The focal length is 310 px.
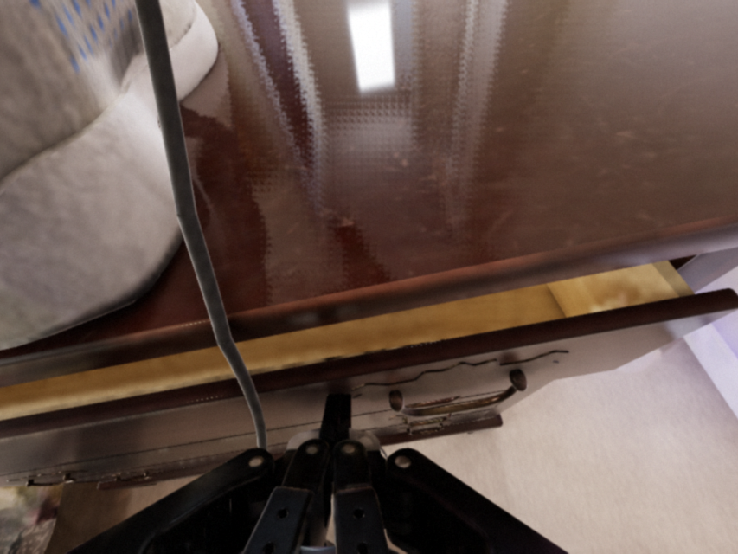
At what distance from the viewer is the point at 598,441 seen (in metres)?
0.715

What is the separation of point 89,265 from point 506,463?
85.7cm

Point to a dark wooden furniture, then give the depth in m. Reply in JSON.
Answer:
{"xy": [112, 461], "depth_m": 0.425}

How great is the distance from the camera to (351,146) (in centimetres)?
12.8

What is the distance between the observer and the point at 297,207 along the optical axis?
4.50 inches

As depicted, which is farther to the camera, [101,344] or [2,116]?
[101,344]

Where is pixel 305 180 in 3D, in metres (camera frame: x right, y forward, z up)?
(-0.026, 0.121, 0.038)

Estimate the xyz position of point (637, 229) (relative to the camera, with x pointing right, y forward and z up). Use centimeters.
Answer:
(7.6, 9.1, 1.4)

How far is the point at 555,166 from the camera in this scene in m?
0.107

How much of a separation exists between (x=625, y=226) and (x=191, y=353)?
27.2 cm

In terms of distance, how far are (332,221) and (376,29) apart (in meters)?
0.146

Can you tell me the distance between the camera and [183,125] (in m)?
0.156

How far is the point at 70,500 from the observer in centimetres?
79.2

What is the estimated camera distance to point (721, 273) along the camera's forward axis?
16.1 cm

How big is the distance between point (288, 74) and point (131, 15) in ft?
0.234

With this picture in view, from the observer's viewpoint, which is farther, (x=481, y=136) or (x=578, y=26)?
(x=578, y=26)

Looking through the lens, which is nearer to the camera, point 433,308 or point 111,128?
point 111,128

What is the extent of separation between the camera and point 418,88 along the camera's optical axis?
14.3 cm
